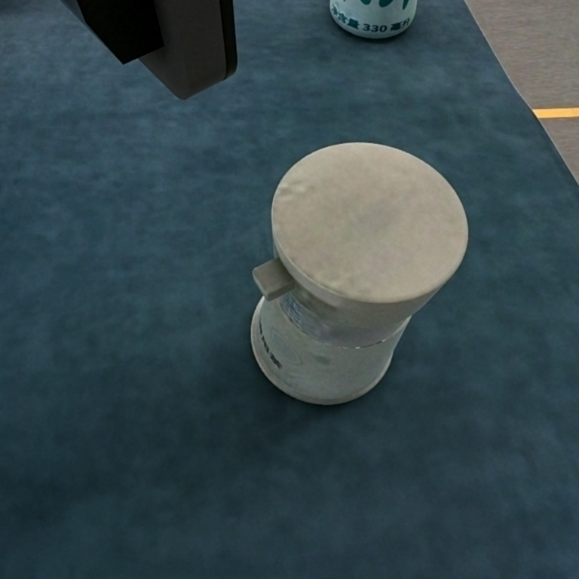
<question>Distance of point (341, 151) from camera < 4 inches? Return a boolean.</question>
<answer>false</answer>
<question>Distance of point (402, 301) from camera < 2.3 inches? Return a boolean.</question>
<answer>false</answer>
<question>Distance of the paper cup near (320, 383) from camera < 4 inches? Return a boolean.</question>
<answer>false</answer>
